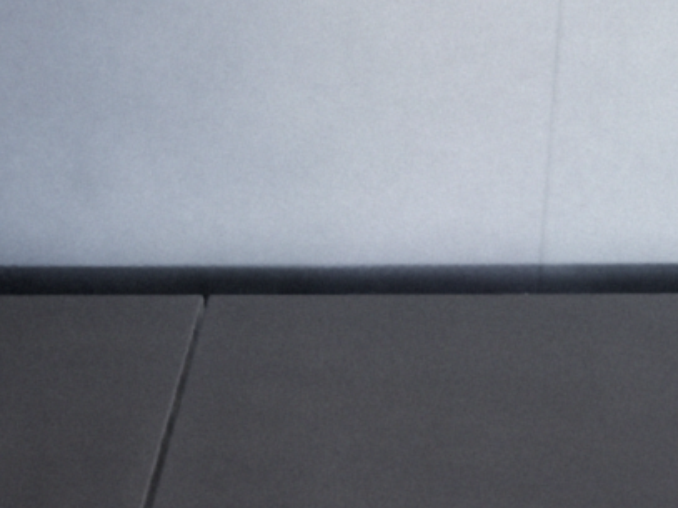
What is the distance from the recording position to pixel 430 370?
87.9 cm

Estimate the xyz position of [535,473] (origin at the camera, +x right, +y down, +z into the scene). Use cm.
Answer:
(13.2, 14.7, 75.1)

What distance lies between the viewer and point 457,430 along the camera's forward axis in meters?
0.800

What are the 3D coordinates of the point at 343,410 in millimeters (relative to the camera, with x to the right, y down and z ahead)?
(4, 115, 826)

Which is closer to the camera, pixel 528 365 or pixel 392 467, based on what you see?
pixel 392 467

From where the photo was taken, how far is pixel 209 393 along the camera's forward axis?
850 millimetres

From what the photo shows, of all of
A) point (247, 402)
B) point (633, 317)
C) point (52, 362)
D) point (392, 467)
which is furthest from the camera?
point (633, 317)

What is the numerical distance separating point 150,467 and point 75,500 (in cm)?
5.7

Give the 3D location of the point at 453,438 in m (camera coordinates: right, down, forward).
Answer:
(0.081, 0.130, 0.791)

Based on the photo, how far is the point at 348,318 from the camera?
0.960m

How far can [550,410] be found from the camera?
0.823 meters

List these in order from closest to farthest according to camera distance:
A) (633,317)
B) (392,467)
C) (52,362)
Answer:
(392,467) < (52,362) < (633,317)

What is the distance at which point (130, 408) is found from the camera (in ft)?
2.728

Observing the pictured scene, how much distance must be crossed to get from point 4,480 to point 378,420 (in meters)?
0.264

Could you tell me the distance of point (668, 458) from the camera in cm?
76.6

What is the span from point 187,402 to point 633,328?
375 mm

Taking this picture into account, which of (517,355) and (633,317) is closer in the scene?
(517,355)

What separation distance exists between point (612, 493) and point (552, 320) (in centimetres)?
24.5

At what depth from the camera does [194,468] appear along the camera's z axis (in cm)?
76.0

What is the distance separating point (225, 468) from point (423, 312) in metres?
0.275

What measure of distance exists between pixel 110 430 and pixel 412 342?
259mm

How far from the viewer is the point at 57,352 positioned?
0.912m
